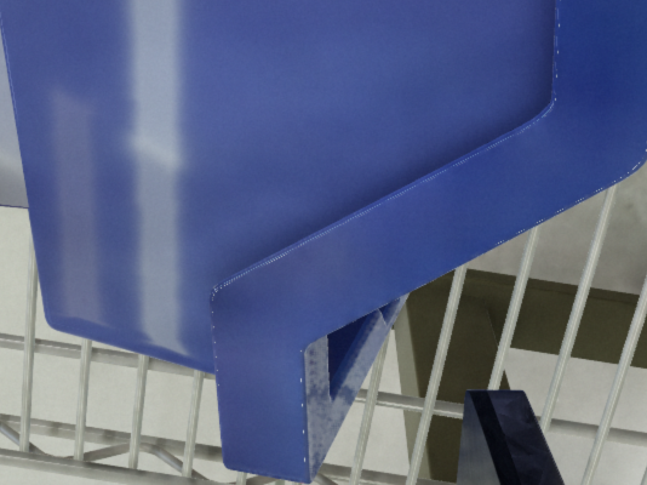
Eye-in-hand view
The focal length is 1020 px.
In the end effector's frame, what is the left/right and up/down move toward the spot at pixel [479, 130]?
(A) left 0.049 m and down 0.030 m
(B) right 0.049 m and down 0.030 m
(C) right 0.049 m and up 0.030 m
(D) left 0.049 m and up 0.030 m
(C) right 0.049 m and up 0.030 m

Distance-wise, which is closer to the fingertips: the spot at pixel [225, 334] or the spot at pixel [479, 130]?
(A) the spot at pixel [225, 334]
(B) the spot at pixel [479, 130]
(A) the spot at pixel [225, 334]

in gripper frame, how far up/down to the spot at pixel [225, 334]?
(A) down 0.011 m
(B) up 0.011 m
(A) down 0.011 m

